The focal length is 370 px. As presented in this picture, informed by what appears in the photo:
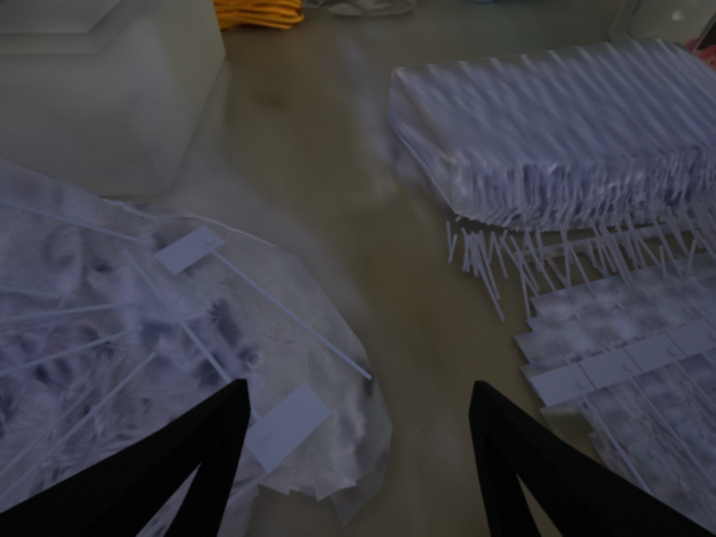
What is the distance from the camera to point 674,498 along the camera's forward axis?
0.206 meters

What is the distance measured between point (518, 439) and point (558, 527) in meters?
0.017

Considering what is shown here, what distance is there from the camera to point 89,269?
0.667 feet

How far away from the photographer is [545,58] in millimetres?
426

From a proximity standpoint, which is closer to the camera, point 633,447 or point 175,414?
point 175,414

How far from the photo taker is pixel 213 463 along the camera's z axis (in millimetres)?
95

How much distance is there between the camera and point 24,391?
168 mm

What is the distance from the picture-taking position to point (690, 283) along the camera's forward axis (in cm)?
30.4

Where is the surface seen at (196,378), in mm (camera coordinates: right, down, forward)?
(-81, 55, 183)

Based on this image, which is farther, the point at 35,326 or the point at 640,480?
the point at 640,480

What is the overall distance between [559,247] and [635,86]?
8.87 inches

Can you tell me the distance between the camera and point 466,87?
38.6 centimetres

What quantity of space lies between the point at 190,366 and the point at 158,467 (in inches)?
5.07

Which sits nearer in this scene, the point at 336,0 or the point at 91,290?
the point at 91,290

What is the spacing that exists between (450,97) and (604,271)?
218mm

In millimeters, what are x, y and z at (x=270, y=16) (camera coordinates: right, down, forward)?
(-151, -436, 634)

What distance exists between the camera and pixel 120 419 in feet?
0.569

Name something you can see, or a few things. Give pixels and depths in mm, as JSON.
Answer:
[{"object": "tag", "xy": [259, 449], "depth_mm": 160}]
